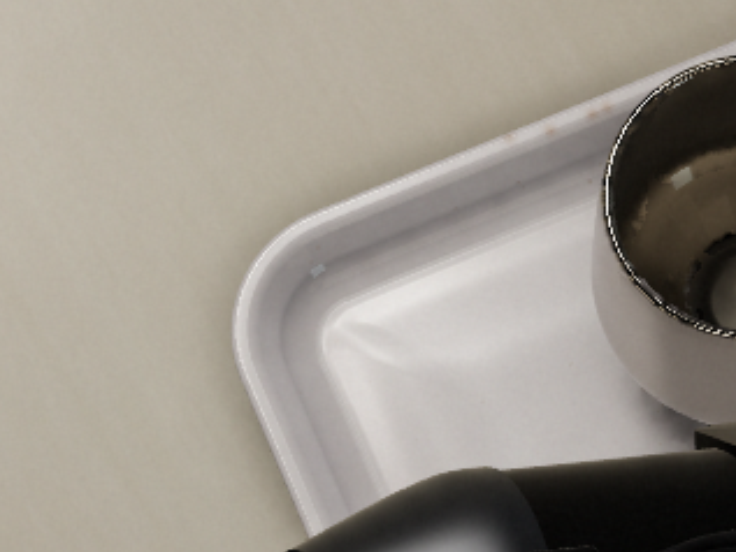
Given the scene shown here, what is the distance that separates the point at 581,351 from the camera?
116.2cm

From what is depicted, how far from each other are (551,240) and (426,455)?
62 mm

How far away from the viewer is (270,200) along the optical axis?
1.184m

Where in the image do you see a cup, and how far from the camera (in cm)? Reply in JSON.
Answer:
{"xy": [711, 279], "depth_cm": 116.0}

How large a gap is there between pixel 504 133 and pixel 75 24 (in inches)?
4.30

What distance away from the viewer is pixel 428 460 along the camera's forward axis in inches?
45.52

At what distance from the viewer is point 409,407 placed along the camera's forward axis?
3.808 ft

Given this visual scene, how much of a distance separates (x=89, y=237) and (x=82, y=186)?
13 millimetres

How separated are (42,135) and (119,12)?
0.120 feet

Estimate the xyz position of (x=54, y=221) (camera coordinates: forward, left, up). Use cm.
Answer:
(118.6, 7.6, 1.3)

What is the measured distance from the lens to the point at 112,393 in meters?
1.170

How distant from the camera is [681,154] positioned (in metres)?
1.150

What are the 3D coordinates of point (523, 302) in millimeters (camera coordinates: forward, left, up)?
(1167, -37, -6)

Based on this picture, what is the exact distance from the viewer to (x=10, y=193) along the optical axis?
46.80 inches

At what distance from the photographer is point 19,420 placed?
1.170 m
